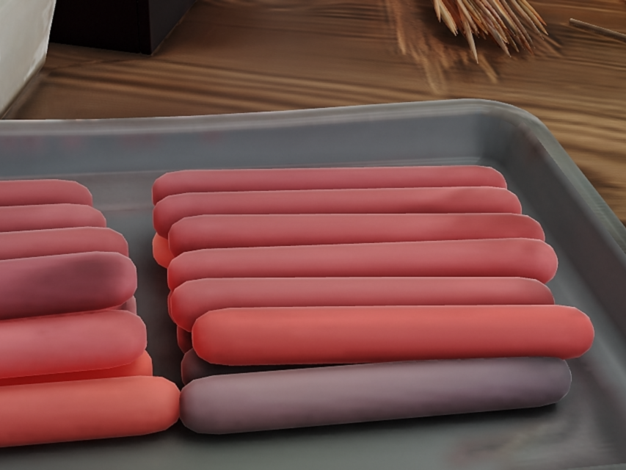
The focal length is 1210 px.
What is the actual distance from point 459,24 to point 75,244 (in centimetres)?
29.0

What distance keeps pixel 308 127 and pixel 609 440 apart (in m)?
0.169

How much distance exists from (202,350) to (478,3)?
303 mm

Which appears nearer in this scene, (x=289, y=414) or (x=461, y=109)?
(x=289, y=414)

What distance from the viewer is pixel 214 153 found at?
426mm

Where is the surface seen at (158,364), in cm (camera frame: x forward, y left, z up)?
(33.0, 4.2, -3.6)

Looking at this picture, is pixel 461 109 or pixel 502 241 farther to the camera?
pixel 461 109

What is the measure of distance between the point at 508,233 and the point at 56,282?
0.135m

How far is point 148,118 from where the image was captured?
0.426 m

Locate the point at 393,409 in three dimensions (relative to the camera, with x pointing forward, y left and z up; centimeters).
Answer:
(30.9, -2.1, -4.5)

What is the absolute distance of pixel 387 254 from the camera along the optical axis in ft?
1.112

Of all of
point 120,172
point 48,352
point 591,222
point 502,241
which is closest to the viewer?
point 48,352

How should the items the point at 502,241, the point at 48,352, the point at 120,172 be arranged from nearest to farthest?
the point at 48,352 → the point at 502,241 → the point at 120,172

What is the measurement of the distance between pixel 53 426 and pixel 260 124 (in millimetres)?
167

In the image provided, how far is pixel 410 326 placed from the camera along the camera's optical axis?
0.312m

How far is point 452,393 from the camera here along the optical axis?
311mm

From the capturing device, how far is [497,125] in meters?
0.443

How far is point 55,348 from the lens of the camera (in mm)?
295

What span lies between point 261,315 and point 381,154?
14.4 cm

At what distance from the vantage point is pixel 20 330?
294mm

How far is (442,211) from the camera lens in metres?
0.365

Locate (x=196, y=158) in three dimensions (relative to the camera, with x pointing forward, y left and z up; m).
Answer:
(0.424, 0.041, 0.027)

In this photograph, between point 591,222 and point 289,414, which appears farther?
point 591,222
